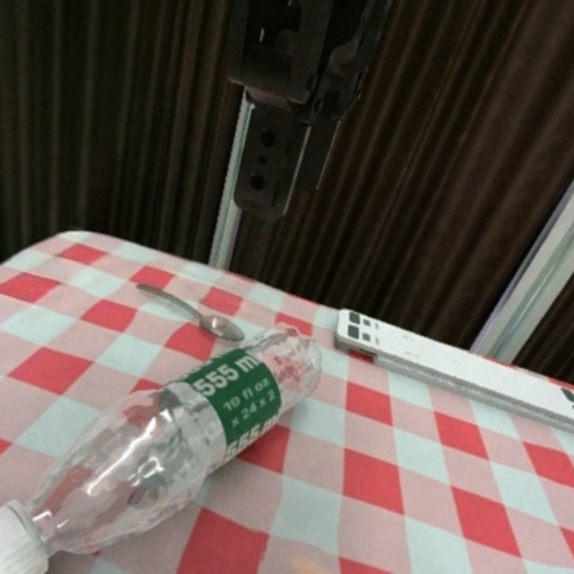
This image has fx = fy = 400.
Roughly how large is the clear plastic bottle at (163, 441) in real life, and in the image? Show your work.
Actual span ≈ 18.8 cm
Endpoints: (43, 544), (296, 328)
Apparent span = sqrt((296 - 43)^2 + (544 - 328)^2) = 333 px
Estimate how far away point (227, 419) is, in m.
0.220
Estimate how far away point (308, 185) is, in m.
0.209
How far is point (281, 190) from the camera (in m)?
0.154
